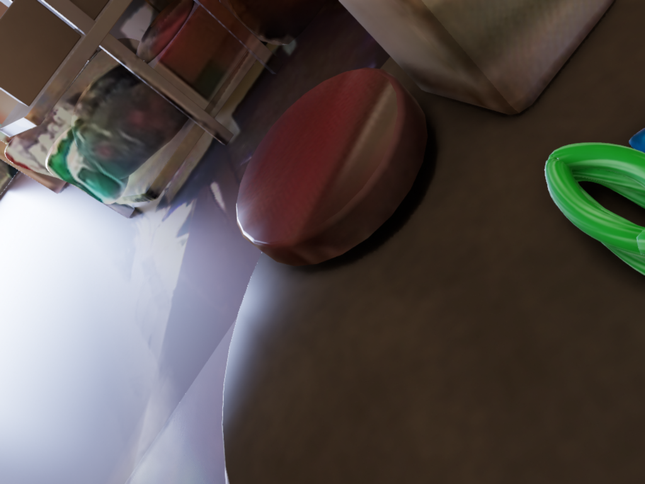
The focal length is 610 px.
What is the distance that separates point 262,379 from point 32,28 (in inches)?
70.82

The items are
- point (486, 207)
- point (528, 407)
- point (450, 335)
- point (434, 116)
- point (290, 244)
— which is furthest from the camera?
point (434, 116)

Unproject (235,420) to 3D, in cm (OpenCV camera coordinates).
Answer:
(-5.4, 11.1, 38.0)

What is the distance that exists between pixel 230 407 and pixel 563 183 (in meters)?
0.242

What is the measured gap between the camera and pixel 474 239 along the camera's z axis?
0.325 meters

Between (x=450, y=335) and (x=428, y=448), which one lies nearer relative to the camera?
(x=428, y=448)

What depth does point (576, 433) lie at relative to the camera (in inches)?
9.68

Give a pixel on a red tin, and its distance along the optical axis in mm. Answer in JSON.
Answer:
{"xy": [297, 187], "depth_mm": 392}

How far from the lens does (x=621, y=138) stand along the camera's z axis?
300 mm

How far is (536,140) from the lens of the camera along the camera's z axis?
1.089 ft

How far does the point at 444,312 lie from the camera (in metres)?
0.315

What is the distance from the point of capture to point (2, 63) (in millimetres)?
1793

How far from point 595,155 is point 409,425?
0.150 metres

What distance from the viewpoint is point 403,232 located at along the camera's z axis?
1.180 feet

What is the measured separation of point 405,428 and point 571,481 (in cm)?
8.2

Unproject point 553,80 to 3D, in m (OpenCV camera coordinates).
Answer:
(0.129, -0.090, 0.342)

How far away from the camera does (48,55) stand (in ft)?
6.062

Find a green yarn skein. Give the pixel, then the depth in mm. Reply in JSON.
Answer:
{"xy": [593, 157], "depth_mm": 263}

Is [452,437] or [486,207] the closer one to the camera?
[452,437]
